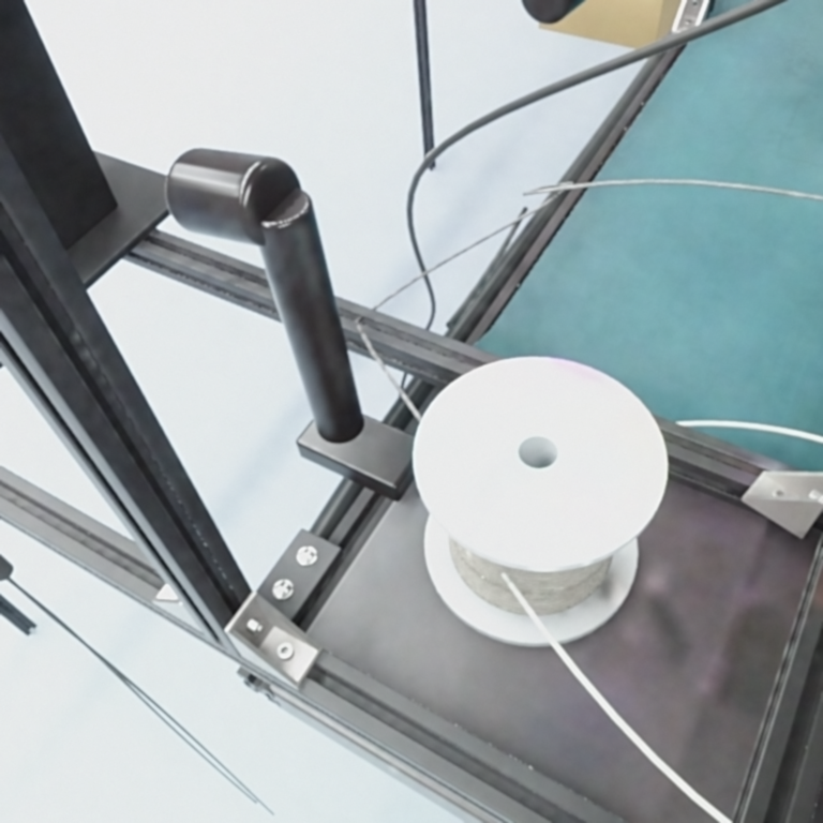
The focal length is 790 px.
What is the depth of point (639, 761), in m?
0.32
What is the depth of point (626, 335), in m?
0.44
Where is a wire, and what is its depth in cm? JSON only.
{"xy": [558, 186], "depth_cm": 47.8}
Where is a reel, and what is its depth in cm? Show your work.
Location: (538, 431)
Opposite edges: (481, 633), (574, 363)
Apparent size = sqrt((574 - 481)**2 + (633 - 363)**2) = 286 px
Real size ~ 12.4 cm
Depth = focal length * real size / apparent size = 790 * 12.4 / 286 = 34.3 cm
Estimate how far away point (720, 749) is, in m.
0.32
